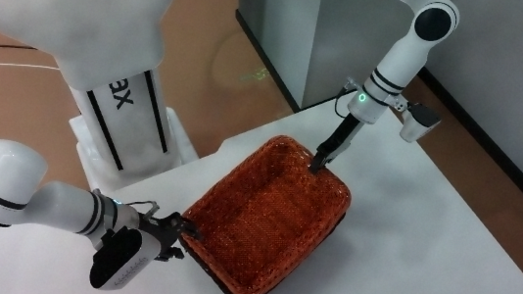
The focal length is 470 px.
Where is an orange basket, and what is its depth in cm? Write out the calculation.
Pixel: (320, 222)
Edges: (228, 173), (306, 257)
Size in the image = √((306 - 228)² + (257 - 173)²) = 115 px
Actual size ≈ 21.3 cm
Distance from the camera = focal length · actual size / size in the image = 470 · 21.3 / 115 = 87.1 cm
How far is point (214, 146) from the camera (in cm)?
200.0
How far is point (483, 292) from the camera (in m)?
0.898
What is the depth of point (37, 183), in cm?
53.5
